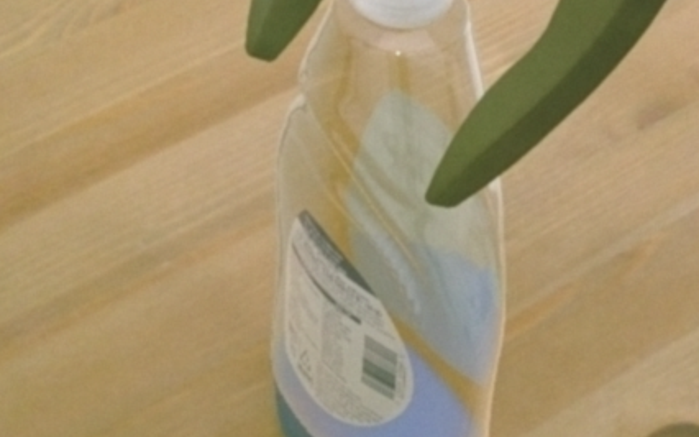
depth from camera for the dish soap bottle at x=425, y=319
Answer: approx. 595 millimetres
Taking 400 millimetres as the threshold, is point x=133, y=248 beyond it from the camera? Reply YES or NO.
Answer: YES
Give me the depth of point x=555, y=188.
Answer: approx. 801 millimetres
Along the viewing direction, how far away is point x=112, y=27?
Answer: approx. 860 millimetres
